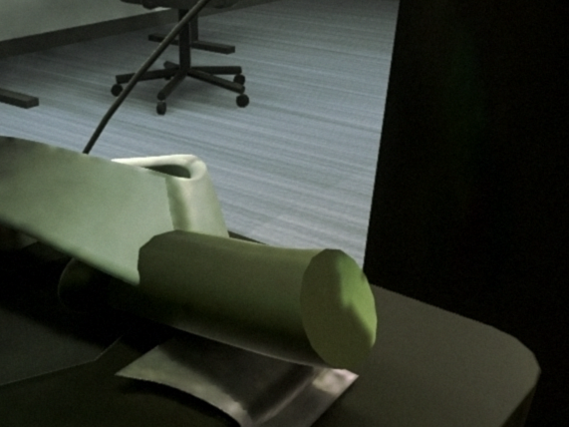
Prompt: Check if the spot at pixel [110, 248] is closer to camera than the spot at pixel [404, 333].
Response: yes

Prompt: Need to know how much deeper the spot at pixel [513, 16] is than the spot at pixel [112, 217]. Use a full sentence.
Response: Compared with the spot at pixel [112, 217], the spot at pixel [513, 16] is farther from the lens by 38.7 cm.

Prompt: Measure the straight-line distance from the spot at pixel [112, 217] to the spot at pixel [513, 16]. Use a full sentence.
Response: Going straight from the spot at pixel [112, 217] to the spot at pixel [513, 16] covers 45.8 cm.

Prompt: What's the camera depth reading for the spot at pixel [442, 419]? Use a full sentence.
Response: Relative to the camera, the spot at pixel [442, 419] sits at a depth of 18.6 cm.

